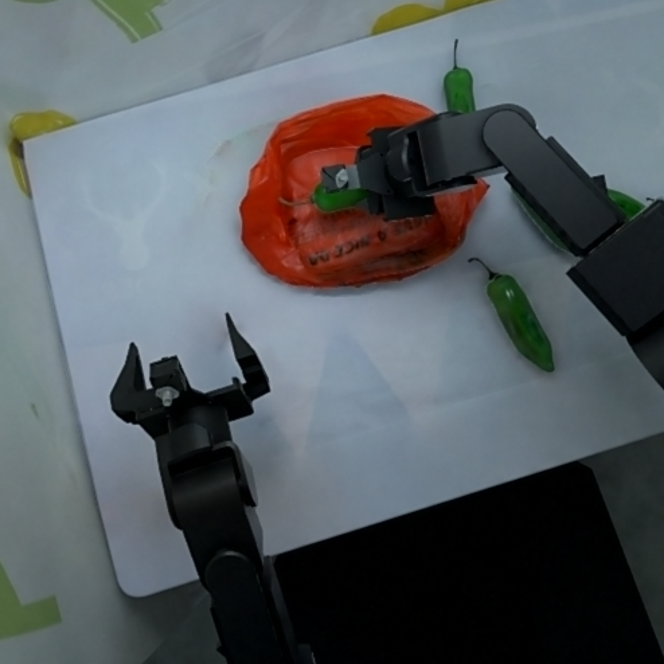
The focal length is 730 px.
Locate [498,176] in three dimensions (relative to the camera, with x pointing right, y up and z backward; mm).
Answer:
(213, 200, -932)

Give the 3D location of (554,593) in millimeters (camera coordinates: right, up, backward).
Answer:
(385, -450, -1319)

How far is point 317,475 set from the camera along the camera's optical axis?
883mm

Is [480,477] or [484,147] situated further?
[480,477]

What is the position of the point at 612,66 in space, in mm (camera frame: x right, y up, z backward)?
(371, 352, -950)

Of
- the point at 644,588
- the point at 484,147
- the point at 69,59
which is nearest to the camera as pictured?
the point at 484,147

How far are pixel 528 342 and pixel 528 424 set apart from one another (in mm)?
99

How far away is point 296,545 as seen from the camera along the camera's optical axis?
872 mm

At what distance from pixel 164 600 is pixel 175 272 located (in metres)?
0.457

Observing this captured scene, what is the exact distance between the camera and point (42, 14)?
0.761m

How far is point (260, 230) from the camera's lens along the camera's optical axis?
898 millimetres

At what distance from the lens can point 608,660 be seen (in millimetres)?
1300

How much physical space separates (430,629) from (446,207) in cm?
79.5

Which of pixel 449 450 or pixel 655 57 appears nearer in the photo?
pixel 449 450

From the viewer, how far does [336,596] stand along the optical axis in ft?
4.359

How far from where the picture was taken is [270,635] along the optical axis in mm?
666

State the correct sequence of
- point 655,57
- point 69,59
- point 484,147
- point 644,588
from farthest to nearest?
point 644,588 > point 655,57 > point 69,59 > point 484,147

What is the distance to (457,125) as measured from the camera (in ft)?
2.251

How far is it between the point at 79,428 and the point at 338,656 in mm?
682

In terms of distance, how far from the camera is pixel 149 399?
696 millimetres

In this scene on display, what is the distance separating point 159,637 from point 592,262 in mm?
714

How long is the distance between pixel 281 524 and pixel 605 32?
2.495 feet

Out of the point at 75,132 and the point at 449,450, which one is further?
the point at 75,132
